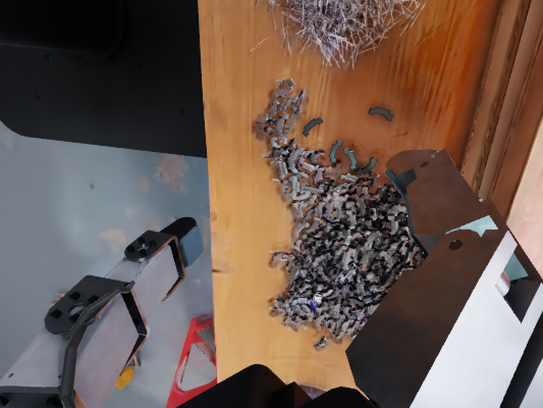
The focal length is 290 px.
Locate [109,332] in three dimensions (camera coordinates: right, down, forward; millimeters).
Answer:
(-71, 56, 129)

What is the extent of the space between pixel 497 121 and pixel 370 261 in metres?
0.162

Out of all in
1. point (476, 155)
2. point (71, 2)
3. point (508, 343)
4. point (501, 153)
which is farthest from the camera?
point (71, 2)

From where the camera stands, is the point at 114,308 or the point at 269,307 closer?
the point at 114,308

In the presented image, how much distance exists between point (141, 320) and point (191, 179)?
3.462 feet

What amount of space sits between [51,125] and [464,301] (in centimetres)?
90.3

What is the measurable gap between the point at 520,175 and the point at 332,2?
18.4cm

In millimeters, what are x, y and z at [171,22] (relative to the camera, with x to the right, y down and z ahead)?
(-199, -361, 586)

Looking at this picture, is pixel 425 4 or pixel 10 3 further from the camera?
pixel 10 3

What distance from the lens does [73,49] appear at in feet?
1.852

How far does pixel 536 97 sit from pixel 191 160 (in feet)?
3.522

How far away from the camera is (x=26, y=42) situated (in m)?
0.467

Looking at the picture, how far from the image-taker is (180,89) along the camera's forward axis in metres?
0.635

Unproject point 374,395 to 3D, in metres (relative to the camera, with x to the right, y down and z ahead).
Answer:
(0.024, 0.044, 0.066)

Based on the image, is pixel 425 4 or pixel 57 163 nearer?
pixel 425 4

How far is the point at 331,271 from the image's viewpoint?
307 mm

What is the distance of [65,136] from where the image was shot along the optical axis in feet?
2.385

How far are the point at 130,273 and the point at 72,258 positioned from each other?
1594mm

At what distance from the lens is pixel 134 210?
127.0cm

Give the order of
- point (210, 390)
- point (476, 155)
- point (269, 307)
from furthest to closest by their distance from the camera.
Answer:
1. point (269, 307)
2. point (476, 155)
3. point (210, 390)

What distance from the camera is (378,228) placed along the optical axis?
28.3 cm

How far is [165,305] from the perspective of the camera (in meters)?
1.473

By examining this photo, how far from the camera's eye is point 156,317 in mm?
1520
